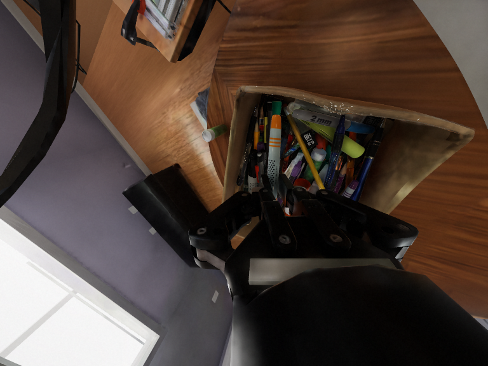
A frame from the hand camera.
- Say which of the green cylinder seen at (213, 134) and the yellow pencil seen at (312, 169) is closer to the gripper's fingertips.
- The yellow pencil
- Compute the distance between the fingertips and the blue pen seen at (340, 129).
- Around 0.104 metres
